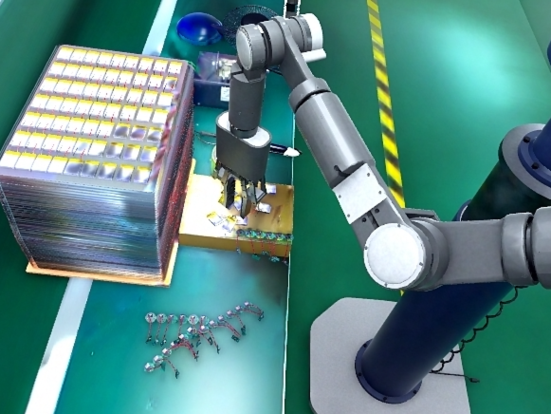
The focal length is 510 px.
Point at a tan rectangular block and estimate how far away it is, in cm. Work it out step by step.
Position in the image: (283, 200)
Edges: (183, 209), (292, 221)
Apparent span = √((292 − 183)² + (221 − 209)²) = 110 px
Physical span ≈ 20.9 cm
Distance from the camera = focal length × physical span / apparent span = 510 × 20.9 / 110 = 96.9 cm
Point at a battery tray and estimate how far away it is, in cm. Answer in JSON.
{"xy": [81, 180], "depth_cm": 70.9}
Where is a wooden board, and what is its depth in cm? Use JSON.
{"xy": [172, 262], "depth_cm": 93.5}
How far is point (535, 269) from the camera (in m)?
0.488
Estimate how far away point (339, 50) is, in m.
2.668
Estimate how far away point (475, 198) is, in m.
0.970
